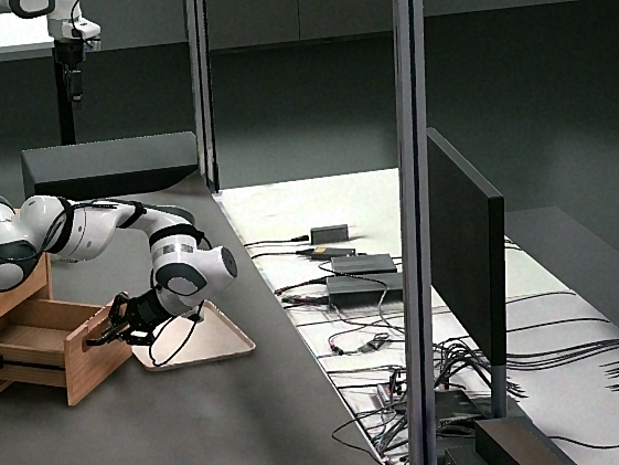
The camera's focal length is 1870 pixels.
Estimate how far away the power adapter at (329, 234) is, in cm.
515.5
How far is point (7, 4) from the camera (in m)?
4.66
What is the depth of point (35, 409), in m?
4.00
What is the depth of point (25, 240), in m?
3.62
